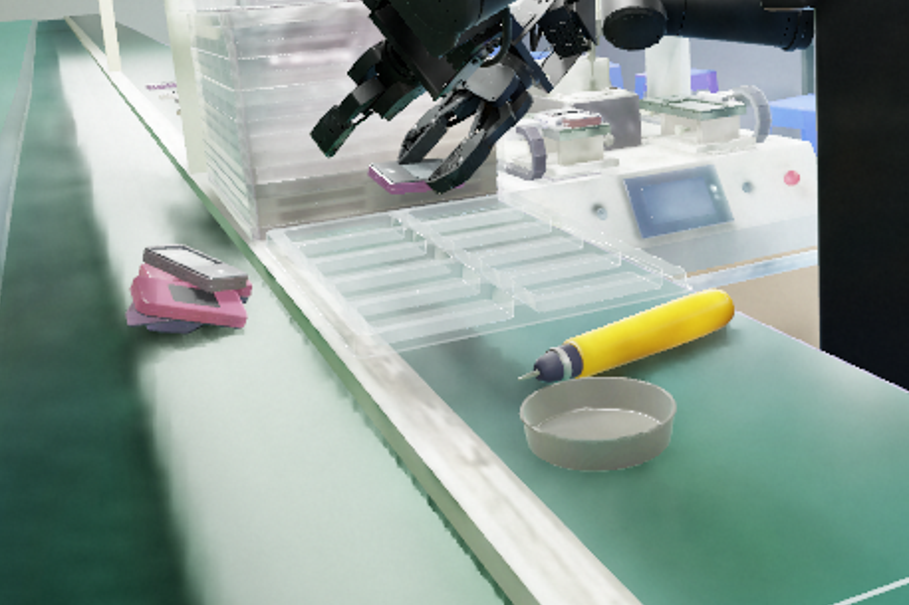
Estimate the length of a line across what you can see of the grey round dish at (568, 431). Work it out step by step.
Actual size ≈ 9.8 cm
Edges: (523, 424), (672, 424)
Size in pixels = 672 - 523 = 149 px
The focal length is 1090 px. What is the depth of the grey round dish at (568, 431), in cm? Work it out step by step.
Distance from the camera = focal length * actual size / size in pixels = 1090 * 9.8 / 149 = 71.7 cm
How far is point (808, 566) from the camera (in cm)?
58.2
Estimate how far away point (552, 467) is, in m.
0.714
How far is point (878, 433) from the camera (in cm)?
72.9
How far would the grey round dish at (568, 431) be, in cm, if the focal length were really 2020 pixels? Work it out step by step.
Distance from the camera = focal length * actual size / size in pixels = 2020 * 9.8 / 149 = 132.9 cm
